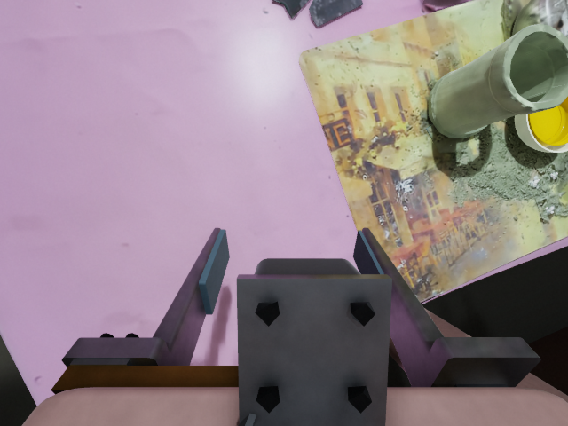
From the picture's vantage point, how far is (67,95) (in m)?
0.213

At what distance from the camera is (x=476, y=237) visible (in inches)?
10.94

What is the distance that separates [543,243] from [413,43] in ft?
0.940

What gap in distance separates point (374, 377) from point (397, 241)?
0.247 meters

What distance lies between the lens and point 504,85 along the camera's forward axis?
187mm

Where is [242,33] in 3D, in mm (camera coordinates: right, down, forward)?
(-41, -177, 231)

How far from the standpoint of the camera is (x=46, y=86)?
210 mm

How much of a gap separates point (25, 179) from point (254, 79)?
0.758 ft

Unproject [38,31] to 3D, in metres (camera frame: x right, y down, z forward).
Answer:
(-0.219, -0.162, 0.207)

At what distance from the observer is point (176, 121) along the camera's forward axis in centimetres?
22.7

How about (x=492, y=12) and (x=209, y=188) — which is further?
(x=492, y=12)

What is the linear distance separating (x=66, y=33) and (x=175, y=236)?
207mm

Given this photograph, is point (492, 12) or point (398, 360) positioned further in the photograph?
point (398, 360)

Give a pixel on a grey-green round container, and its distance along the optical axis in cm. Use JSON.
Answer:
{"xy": [530, 74], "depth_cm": 22.0}

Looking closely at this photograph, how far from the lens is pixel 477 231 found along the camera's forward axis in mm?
278

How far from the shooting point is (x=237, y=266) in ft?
0.793

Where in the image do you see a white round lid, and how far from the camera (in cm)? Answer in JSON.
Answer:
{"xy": [527, 133], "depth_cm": 25.3}

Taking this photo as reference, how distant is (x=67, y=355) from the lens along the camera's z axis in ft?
0.219

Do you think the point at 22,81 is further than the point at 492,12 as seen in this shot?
No
